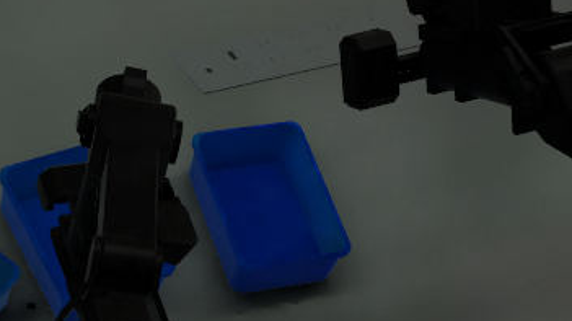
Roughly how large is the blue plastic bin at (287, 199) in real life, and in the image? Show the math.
True size ~ 17.8 cm
Edge pixels: (239, 127), (297, 284)
Apparent size = sqrt((297 - 239)**2 + (284 - 127)**2) = 167 px
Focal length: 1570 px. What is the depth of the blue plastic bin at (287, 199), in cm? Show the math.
Depth = focal length * true size / apparent size = 1570 * 17.8 / 167 = 167.3 cm
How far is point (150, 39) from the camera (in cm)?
174.7
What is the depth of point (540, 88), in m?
1.175
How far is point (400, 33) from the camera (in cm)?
180.9
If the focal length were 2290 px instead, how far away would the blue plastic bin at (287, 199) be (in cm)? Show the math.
Depth = focal length * true size / apparent size = 2290 * 17.8 / 167 = 244.1 cm
